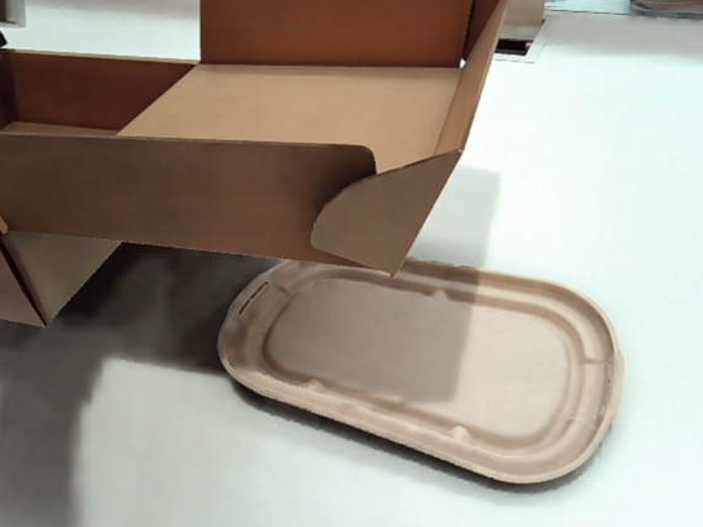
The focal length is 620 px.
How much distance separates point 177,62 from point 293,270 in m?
0.173

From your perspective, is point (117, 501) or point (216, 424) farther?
point (216, 424)

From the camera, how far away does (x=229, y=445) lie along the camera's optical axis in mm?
296

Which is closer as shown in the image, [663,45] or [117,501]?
[117,501]

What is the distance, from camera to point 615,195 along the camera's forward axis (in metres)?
0.427

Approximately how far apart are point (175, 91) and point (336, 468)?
0.250 m

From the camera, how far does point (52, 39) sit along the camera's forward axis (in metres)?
0.771

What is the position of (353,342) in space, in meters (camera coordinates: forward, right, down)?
(0.326, 0.001, 0.042)

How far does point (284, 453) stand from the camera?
0.954 feet

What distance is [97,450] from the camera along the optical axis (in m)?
0.299

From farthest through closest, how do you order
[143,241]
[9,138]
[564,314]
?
[564,314], [143,241], [9,138]

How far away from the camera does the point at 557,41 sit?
25.15 inches

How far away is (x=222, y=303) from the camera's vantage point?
1.225ft

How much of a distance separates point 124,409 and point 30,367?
71mm

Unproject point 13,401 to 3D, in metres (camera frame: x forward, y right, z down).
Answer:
(0.327, -0.181, 0.073)

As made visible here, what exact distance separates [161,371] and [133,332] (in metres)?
0.039

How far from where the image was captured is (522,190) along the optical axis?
440 mm

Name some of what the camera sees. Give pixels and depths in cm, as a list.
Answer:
- brown cardboard box (215,148): 20.7 cm
- beige lid (531,351): 31.3 cm
